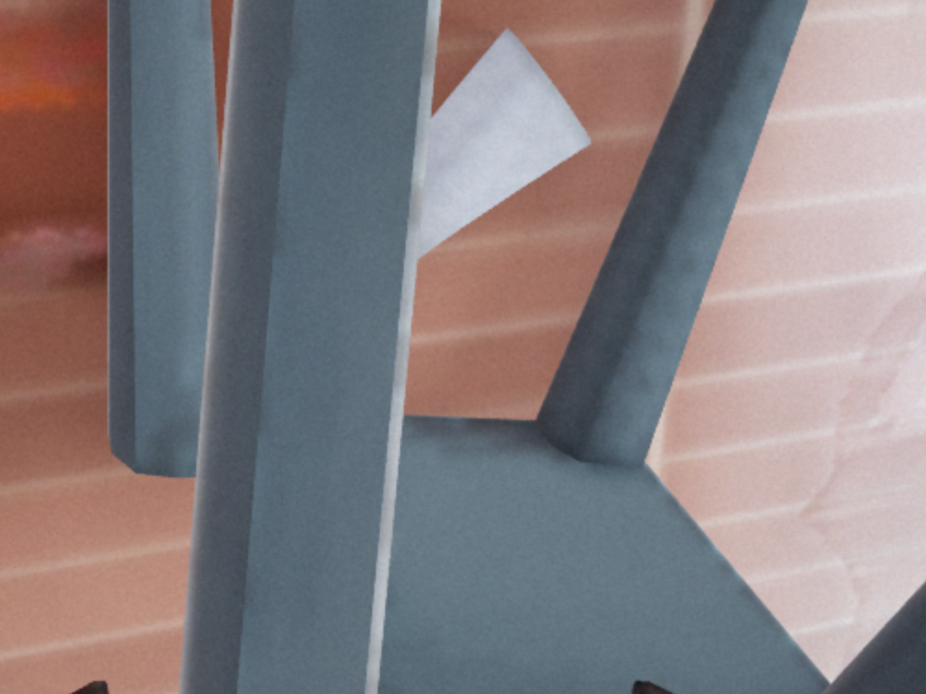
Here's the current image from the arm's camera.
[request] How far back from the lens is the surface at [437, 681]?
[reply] The surface at [437, 681] lies at roughly 357 millimeters from the camera.
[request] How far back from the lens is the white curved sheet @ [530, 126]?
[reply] The white curved sheet @ [530, 126] lies at roughly 434 millimeters from the camera.
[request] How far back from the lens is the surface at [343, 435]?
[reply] The surface at [343, 435] lies at roughly 205 millimeters from the camera.
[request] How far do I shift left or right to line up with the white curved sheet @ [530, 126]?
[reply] With respect to the gripper tips, the lateral displacement of the white curved sheet @ [530, 126] is 63 millimeters to the right.
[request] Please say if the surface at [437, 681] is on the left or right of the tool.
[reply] Relative to the gripper, the surface at [437, 681] is on the right.
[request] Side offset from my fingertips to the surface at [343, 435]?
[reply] Laterally, the surface at [343, 435] lies away from the gripper tips by 4 millimeters to the left.
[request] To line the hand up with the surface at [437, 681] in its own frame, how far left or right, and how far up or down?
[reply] To line the gripper up with the surface at [437, 681] in its own frame, it should move 23 millimeters to the right and 63 millimeters down.
